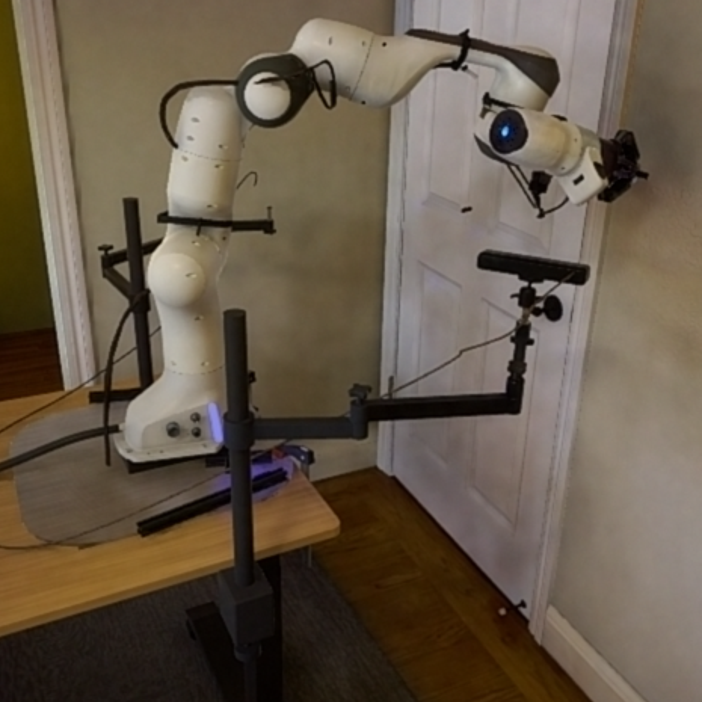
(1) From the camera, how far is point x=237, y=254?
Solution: 2.32 metres.
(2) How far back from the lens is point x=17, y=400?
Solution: 1.66 metres.
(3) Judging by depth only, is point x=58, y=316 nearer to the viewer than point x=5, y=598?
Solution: No.
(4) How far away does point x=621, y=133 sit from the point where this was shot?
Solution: 1.33 metres.
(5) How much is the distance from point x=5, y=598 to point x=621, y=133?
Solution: 1.22 metres.
